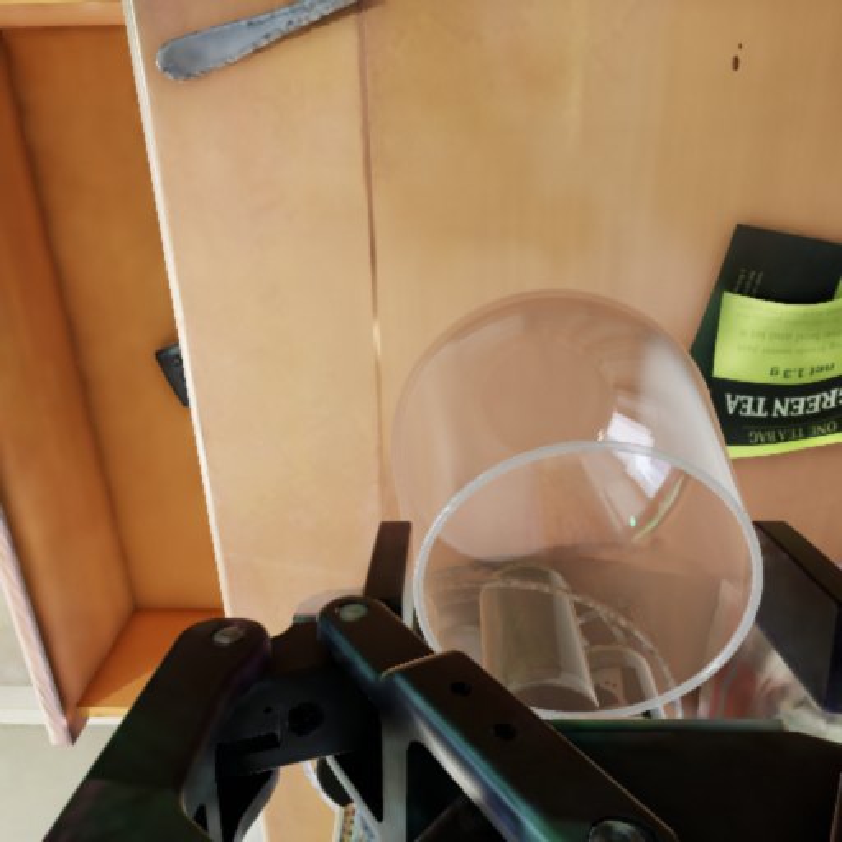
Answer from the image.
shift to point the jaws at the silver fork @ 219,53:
11.2 cm to the left, 13.5 cm up
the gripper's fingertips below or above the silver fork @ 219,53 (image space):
below
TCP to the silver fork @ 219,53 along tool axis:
12.4 cm
